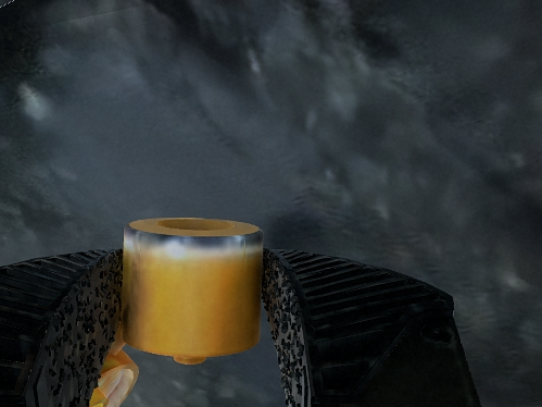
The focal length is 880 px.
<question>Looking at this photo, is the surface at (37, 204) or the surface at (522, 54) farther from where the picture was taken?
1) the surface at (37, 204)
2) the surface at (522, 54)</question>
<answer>1</answer>
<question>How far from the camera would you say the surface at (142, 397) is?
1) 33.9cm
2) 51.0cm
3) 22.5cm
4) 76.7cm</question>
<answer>1</answer>
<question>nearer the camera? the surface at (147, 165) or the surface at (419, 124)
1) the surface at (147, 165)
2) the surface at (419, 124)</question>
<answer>2</answer>
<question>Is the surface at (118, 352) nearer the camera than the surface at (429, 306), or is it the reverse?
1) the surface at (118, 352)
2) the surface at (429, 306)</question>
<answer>2</answer>
